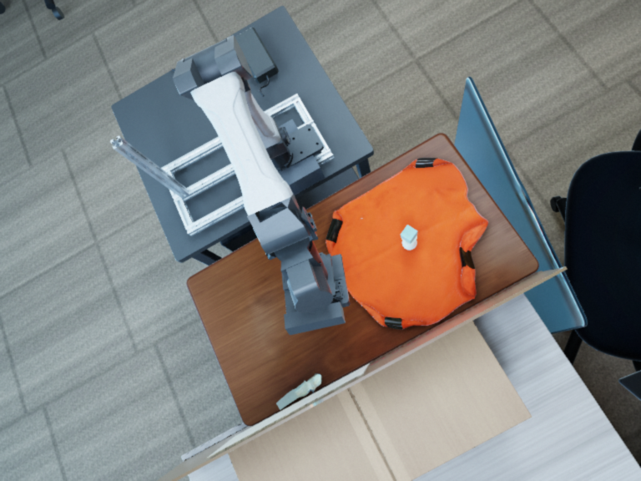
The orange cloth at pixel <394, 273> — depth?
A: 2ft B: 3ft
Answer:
B
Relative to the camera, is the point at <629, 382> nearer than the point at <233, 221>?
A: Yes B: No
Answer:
A
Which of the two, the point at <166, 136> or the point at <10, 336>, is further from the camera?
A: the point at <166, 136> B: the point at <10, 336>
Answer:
B
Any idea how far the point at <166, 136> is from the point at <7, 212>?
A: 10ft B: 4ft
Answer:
B
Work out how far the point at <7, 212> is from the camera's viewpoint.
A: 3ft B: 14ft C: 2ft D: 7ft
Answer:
D
